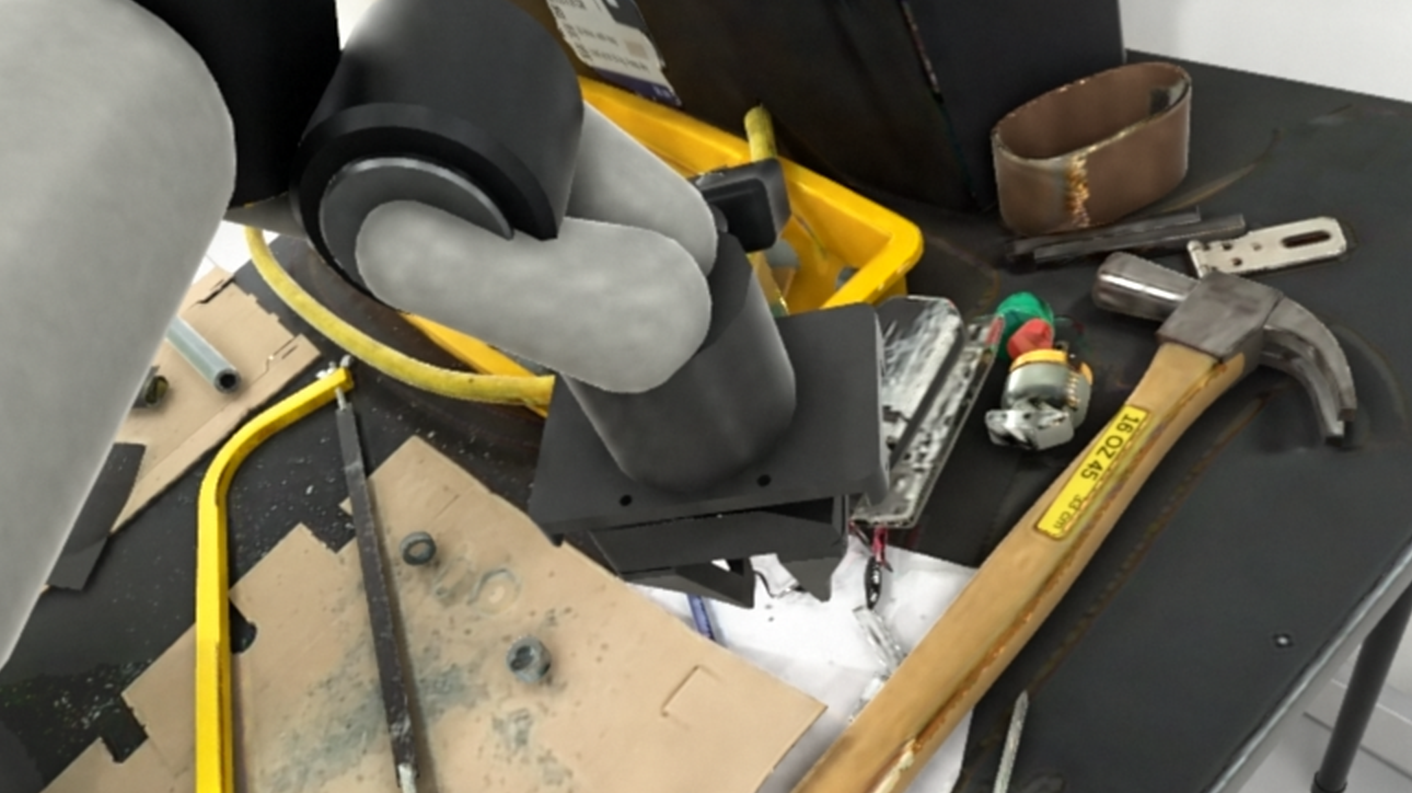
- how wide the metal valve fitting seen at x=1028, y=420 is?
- 37 mm.
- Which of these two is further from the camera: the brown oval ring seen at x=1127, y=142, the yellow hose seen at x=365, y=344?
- The yellow hose.
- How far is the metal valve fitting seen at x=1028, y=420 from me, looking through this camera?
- 455 mm.
